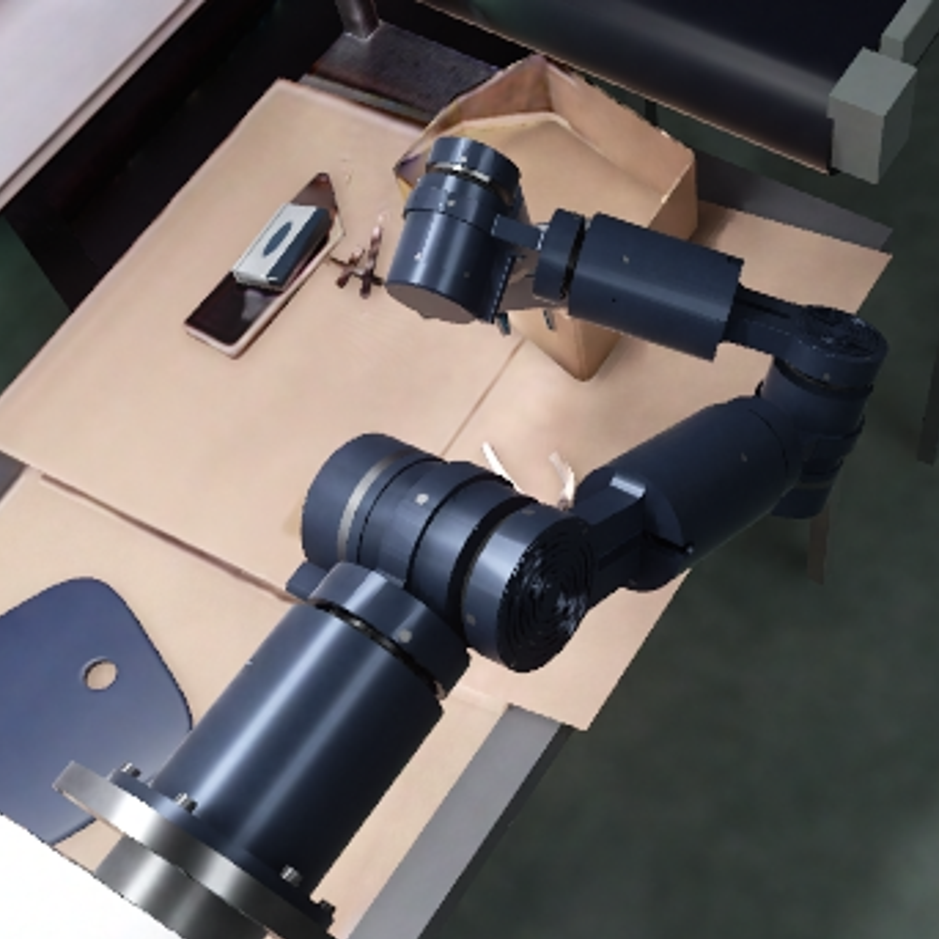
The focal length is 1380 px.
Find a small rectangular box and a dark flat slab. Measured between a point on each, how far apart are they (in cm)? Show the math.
Small rectangular box: pixel (273, 242), depth ≈ 144.5 cm
Dark flat slab: pixel (221, 322), depth ≈ 143.1 cm
Difference across the image ≈ 10.0 cm
Depth difference = 144.5 - 143.1 = 1.4 cm
Total distance = √(difference across the image² + depth difference²) = √(10.0² + 1.4²) = 10.1 cm
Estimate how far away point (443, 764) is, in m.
1.227
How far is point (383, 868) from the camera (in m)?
1.190
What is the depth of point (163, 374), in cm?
141.8
